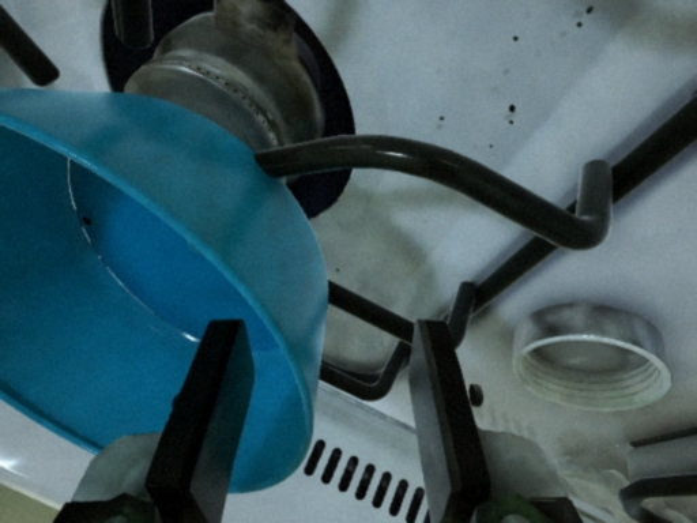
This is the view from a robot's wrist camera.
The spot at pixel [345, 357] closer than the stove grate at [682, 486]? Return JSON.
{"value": false}
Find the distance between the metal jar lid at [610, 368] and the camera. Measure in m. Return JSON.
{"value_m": 0.142}
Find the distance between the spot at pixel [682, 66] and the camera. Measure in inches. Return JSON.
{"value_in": 3.4}
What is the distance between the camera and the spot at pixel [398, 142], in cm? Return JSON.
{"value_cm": 7.7}
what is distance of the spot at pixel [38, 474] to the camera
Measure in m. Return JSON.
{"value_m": 0.203}
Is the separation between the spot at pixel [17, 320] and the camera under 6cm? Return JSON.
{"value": false}
